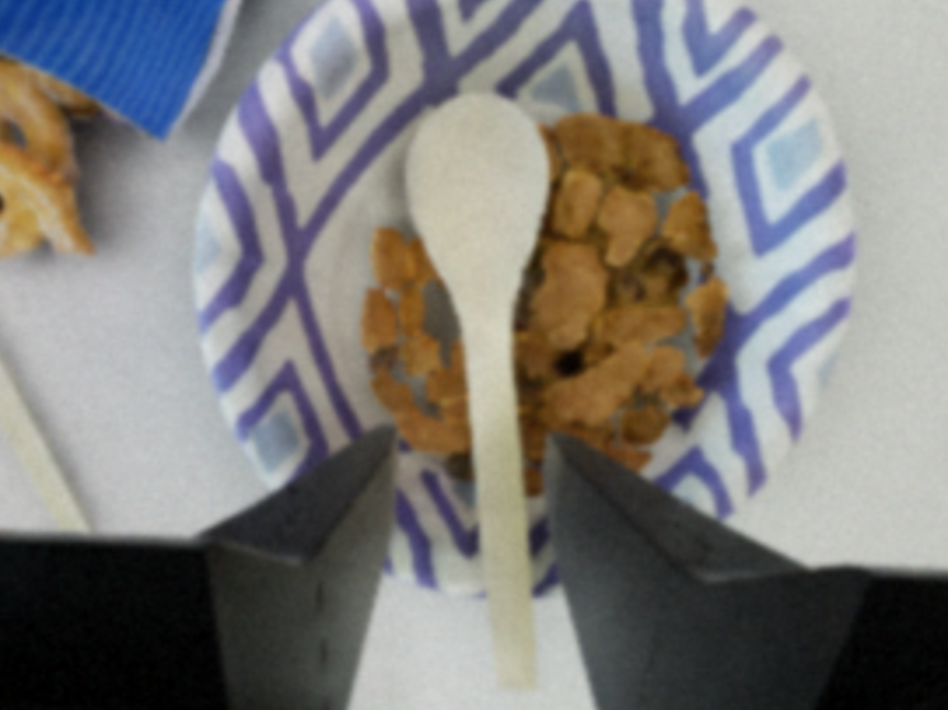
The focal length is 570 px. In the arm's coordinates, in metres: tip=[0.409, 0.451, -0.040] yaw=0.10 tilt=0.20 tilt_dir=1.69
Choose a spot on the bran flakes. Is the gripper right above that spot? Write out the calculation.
Bran flakes: pixel (617, 327)
Where the gripper would land: (464, 402)
Error right in the image ≈ 0.039 m
Error up in the image ≈ 0.022 m
Image right, in the arm's axes = (cos(yaw), sin(yaw)) = (cos(0.10), sin(0.10)) = (0.995, 0.100)
Image up, in the arm's axes = (-sin(yaw), cos(yaw)) = (-0.100, 0.995)
Move = error right × image right + error up × image up = 0.039 × (0.995, 0.100) + 0.022 × (-0.100, 0.995) = (0.037, 0.026) m
Target = tip + move = (0.409, 0.451) + (0.037, 0.026) = (0.446, 0.477) m
Length of the move = √(0.037² + 0.026²) = 0.045 m
Lined up (within 0.02 m)? 0.045 ≥ 0.02, so no
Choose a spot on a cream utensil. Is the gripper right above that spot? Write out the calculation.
Cream utensil: pixel (494, 183)
Where the gripper would land: (464, 402)
Error right in the image ≈ 0.005 m
Error up in the image ≈ 0.058 m
Image right, in the arm's axes = (cos(yaw), sin(yaw)) = (cos(0.10), sin(0.10)) = (0.995, 0.100)
Image up, in the arm's axes = (-sin(yaw), cos(yaw)) = (-0.100, 0.995)
Move = error right × image right + error up × image up = 0.005 × (0.995, 0.100) + 0.058 × (-0.100, 0.995) = (-0.001, 0.058) m
Target = tip + move = (0.409, 0.451) + (-0.001, 0.058) = (0.408, 0.509) m
Length of the move = √((-0.001)² + 0.058²) = 0.058 m
Lined up (within 0.02 m)? 0.058 ≥ 0.02, so no
